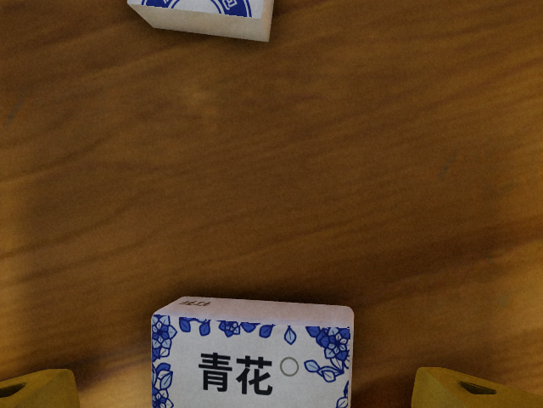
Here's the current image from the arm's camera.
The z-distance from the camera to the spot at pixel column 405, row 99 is four inches.
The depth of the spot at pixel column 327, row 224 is four inches.
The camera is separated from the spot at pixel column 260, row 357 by three inches.
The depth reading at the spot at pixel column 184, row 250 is four inches.
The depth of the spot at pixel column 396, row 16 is four inches.
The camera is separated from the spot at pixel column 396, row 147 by four inches.
